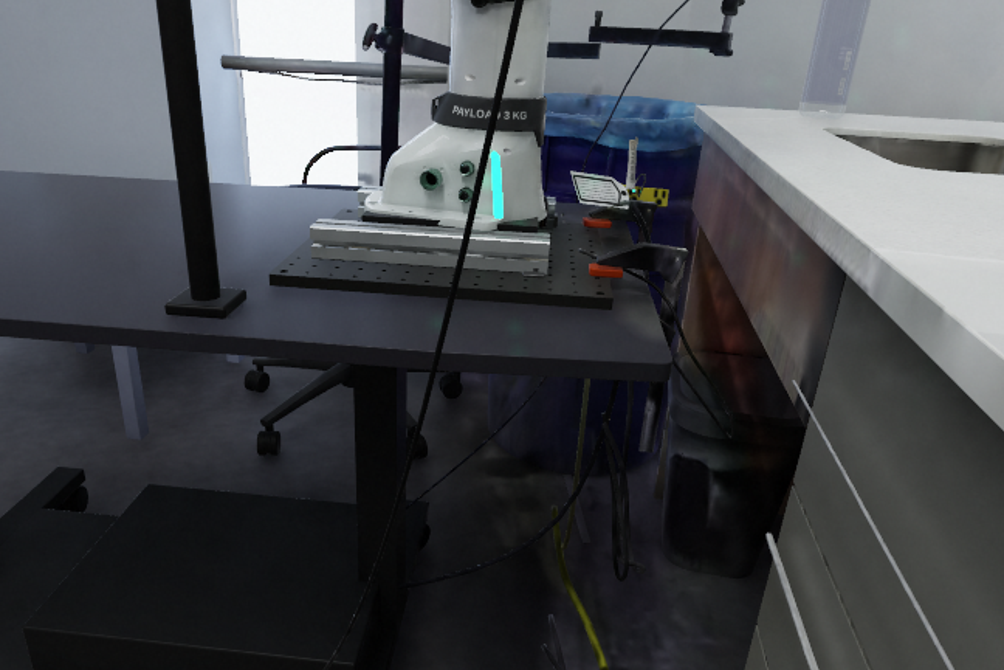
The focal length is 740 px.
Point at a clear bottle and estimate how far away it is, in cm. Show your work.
Location: (829, 55)
Endpoints: (813, 41), (859, 52)
Size in the image = sqrt((859 - 813)^2 + (52 - 41)^2) = 47 px
Real size: about 7.3 cm
Distance from the camera = focal length * real size / size in the image = 740 * 7.3 / 47 = 114.9 cm
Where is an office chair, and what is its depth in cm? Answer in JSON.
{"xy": [270, 438], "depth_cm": 178.5}
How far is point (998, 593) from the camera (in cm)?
35.1
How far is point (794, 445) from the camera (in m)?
1.272
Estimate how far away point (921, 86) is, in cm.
147.8
